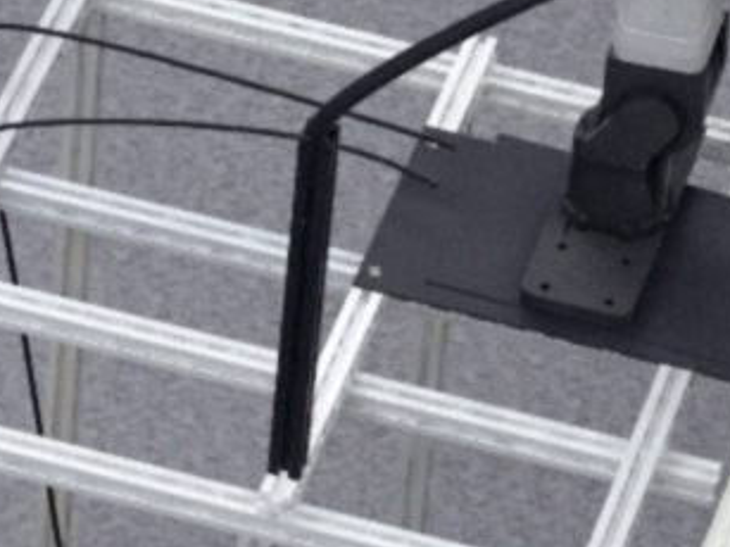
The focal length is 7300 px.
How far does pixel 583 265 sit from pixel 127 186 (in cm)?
110.0

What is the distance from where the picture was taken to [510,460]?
5285 millimetres

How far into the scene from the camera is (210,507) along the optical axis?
4.304 metres

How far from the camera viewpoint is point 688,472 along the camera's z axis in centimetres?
435.6

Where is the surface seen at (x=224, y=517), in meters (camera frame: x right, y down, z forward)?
(-0.083, 0.144, 4.313)

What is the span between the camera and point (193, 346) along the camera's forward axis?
440.7cm

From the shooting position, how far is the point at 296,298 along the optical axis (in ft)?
13.813

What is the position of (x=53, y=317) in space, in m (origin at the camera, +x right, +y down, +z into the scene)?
(-0.189, 0.027, 4.418)

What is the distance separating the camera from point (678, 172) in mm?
4505

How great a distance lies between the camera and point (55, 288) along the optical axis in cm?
483.4

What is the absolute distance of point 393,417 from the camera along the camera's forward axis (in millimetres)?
4391

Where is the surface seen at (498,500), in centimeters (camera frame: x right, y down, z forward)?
(9.6, 16.3, 525.1)

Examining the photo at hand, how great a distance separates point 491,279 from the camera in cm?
443.6
